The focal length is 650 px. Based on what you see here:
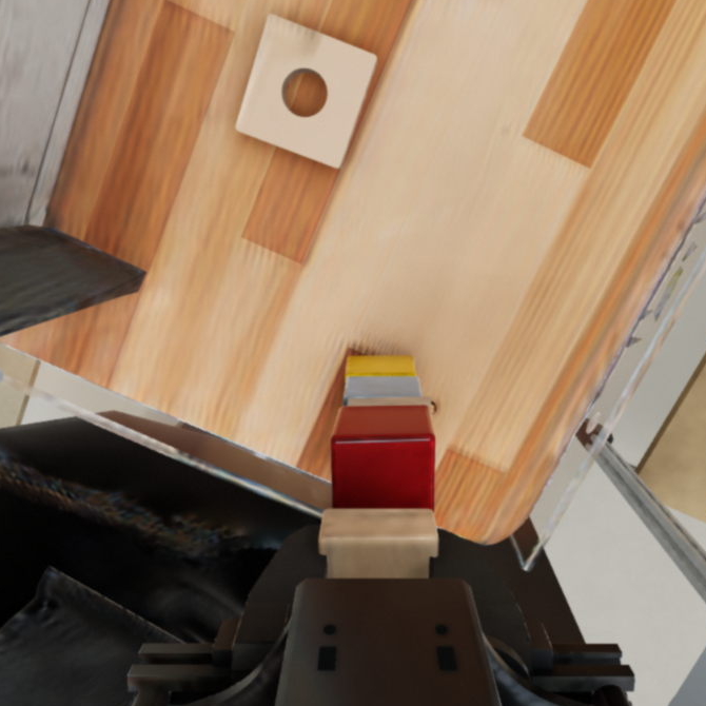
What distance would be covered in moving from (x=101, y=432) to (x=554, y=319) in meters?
0.447

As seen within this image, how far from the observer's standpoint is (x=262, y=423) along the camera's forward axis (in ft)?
0.971

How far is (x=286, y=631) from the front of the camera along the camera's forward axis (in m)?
0.105

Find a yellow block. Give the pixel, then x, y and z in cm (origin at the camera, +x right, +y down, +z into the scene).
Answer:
(389, 364), at (1.5, 0.5, 27.0)

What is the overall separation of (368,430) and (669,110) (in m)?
0.182

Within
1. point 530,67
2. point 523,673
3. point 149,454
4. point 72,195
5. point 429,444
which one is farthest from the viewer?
point 149,454

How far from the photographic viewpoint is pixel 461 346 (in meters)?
0.283

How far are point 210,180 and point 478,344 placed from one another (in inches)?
5.25

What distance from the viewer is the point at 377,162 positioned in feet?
0.872

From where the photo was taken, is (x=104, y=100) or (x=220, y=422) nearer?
(x=104, y=100)

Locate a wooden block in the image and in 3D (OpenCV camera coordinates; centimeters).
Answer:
[340,74], at (-0.5, -10.7, 24.9)

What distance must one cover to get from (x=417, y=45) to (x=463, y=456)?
0.175 metres

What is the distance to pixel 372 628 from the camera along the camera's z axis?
0.307 ft

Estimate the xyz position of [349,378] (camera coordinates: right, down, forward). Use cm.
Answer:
(-0.1, 1.0, 25.3)

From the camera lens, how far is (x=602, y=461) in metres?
0.726

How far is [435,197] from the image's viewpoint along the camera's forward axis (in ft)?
0.879

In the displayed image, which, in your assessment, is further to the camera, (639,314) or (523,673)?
(639,314)

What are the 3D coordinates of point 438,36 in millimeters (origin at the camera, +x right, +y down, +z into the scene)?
(34, -124, 253)

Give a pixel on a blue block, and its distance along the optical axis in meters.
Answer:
(387, 390), 0.238 meters

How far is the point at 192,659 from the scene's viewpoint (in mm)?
136
